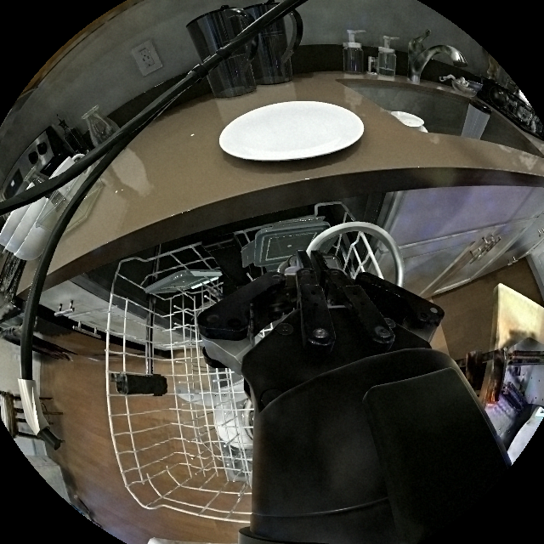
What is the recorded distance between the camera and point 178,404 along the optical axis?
0.94 m

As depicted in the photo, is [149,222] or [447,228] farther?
[447,228]

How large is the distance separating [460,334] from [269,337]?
1318 millimetres

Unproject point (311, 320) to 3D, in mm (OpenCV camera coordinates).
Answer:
(16, 19, 81)

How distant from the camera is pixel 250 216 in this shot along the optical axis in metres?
0.24

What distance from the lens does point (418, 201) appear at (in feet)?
0.86

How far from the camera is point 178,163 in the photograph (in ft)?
0.91

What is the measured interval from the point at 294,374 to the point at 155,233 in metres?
0.24

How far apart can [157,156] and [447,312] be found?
139.8 cm

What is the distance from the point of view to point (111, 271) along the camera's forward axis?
40.5 centimetres

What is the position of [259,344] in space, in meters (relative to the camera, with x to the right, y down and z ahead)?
(-0.005, 0.028, 0.079)

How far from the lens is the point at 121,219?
0.24m

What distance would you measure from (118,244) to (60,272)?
0.18m

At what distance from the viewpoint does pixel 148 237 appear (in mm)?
239

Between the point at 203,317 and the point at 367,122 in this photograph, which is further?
the point at 367,122

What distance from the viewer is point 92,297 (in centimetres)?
37.6

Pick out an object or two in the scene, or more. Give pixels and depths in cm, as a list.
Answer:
- ring (343,227): 18.3 cm
- dishwasher rack (126,382): 30.9 cm
- cabinet door (419,269): 52.2 cm
- soap dispenser (351,59): 38.5 cm
- food box lid (196,274): 39.7 cm

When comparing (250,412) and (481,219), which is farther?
(250,412)
